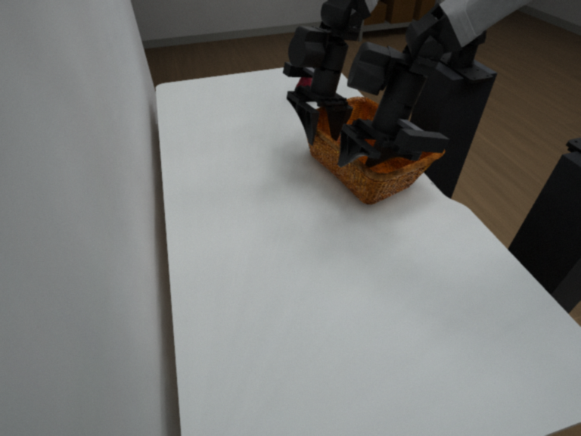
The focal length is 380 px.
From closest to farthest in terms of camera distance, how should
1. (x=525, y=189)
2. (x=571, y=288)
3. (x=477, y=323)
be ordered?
1. (x=477, y=323)
2. (x=571, y=288)
3. (x=525, y=189)

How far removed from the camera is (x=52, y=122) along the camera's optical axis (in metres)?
0.354

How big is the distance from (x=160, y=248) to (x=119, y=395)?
0.482 meters

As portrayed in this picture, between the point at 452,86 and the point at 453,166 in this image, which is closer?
the point at 452,86

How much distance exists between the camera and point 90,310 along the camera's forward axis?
349 mm

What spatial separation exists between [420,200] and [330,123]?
0.874 ft

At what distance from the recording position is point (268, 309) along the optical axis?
61.4cm

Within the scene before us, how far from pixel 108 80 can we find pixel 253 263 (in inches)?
15.84

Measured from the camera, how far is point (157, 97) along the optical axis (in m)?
1.161

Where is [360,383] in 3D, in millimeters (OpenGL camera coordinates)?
(97, -230, -526)

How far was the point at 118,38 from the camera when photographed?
0.858 meters

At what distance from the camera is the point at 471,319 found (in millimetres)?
596

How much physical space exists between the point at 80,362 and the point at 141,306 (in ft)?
0.818

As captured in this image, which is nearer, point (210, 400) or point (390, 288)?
point (210, 400)

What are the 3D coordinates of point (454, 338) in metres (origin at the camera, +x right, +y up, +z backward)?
(0.248, -0.183, -0.573)

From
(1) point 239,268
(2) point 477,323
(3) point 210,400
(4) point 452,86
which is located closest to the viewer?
(3) point 210,400

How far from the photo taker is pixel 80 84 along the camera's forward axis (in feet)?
1.554

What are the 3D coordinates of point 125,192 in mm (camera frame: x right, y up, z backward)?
(-262, 40, -602)

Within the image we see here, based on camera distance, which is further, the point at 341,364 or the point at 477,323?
the point at 477,323

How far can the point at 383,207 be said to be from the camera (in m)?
0.786

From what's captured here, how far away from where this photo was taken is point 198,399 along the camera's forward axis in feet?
1.686

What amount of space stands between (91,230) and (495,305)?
0.597 meters

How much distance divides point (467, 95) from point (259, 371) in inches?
36.25
